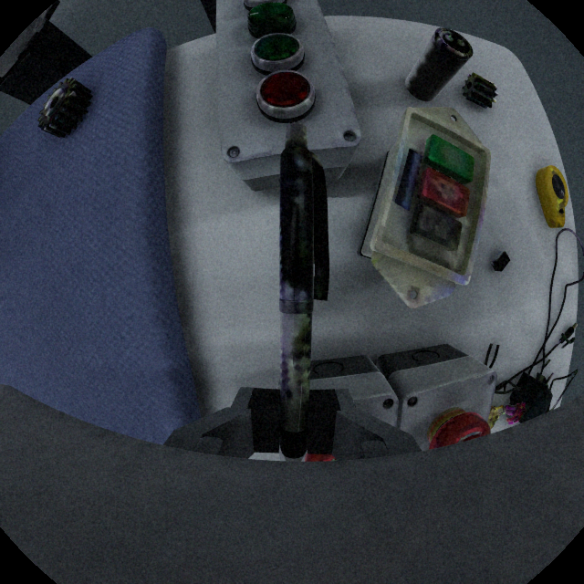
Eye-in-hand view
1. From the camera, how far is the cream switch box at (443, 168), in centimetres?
Roughly 10.2 cm from the viewpoint.
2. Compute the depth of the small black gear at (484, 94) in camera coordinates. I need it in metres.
Roughly 0.134 m.
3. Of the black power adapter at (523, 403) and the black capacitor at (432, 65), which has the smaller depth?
The black capacitor is closest.
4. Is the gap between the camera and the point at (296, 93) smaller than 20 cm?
Yes
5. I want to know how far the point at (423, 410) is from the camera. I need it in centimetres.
Its depth is about 12.6 cm.
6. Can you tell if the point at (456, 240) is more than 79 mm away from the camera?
Yes
